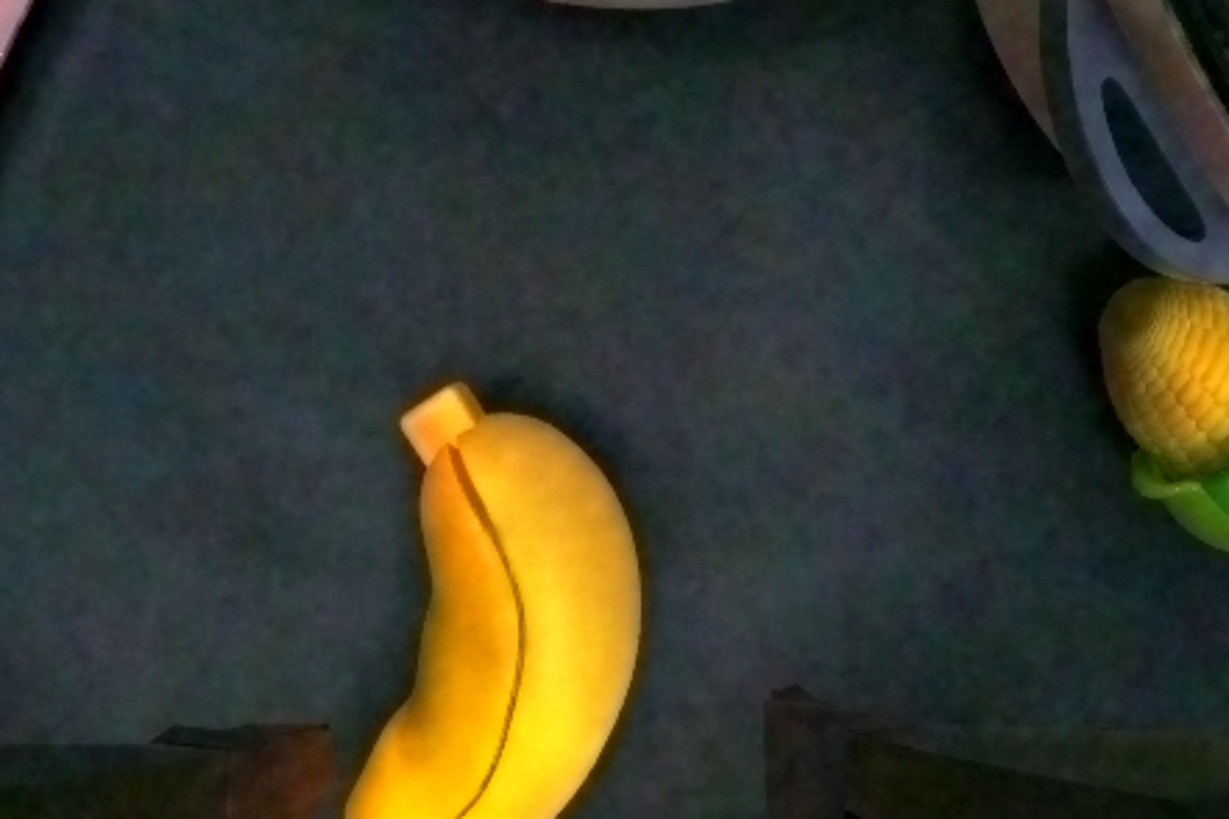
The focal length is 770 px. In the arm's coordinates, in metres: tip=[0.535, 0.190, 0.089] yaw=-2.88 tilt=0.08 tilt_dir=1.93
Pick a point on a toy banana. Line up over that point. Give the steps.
Toy banana: pixel (519, 513)
Spot straight below the gripper: (540, 716)
Gap right in the picture ≈ -0.003 m
Gap up in the picture ≈ 0.030 m
Picture right, in the arm's axes = (cos(yaw), sin(yaw)) = (cos(-2.88), sin(-2.88)) = (-0.966, -0.259)
Picture up, in the arm's axes = (-sin(yaw), cos(yaw)) = (0.259, -0.966)
Move = gap right × picture right + gap up × picture up = -0.003 × (-0.966, -0.259) + 0.030 × (0.259, -0.966) = (0.011, -0.028) m
New position = tip + move = (0.535, 0.190) + (0.011, -0.028) = (0.546, 0.162) m
Distance to move = √(0.011² + (-0.028)²) = 0.030 m
Already lined up (within 0.02 m)? 0.030 ≥ 0.02, so no
